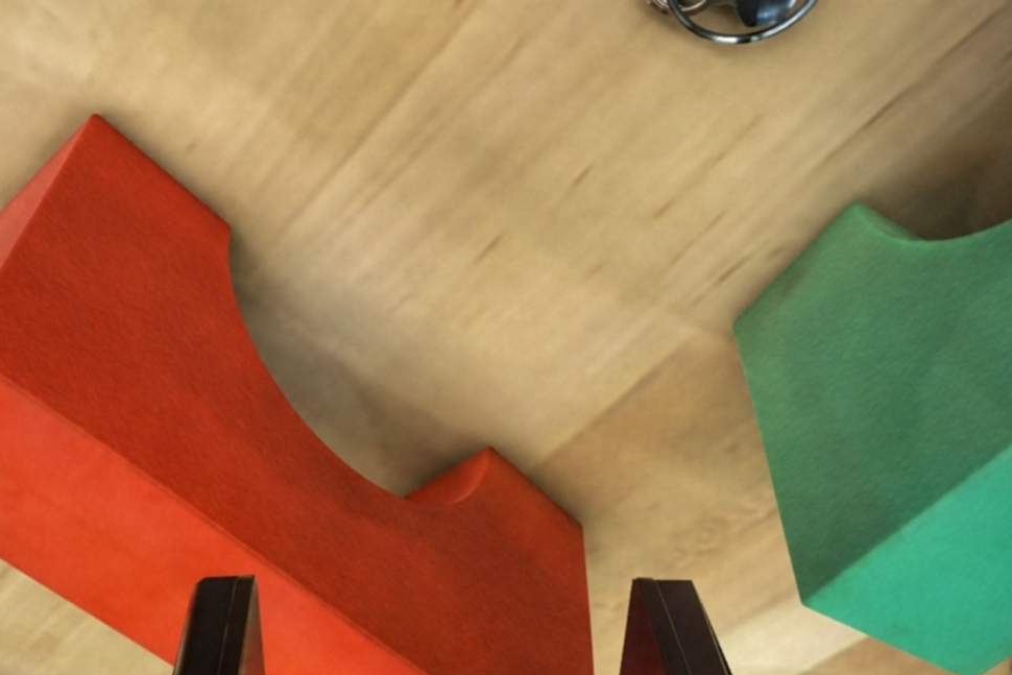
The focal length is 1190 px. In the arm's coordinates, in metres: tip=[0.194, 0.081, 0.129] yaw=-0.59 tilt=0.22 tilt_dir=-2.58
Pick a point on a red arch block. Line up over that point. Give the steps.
Red arch block: at (85, 437)
Going straight down, the gripper lands at: (466, 156)
Gap right in the image ≈ -0.055 m
Gap up in the image ≈ -0.009 m
Image right, in the arm's axes = (cos(yaw), sin(yaw)) = (cos(-0.59), sin(-0.59)) = (0.831, -0.556)
Image up, in the arm's axes = (-sin(yaw), cos(yaw)) = (0.556, 0.831)
Move = gap right × image right + gap up × image up = -0.055 × (0.831, -0.556) + (-0.009) × (0.556, 0.831) = (-0.051, 0.023) m
Target = tip + move = (0.194, 0.081) + (-0.051, 0.023) = (0.143, 0.104) m
Distance to move = √((-0.051)² + 0.023²) = 0.056 m
Lined up to begin with (within 0.02 m)? 0.056 ≥ 0.02, so no
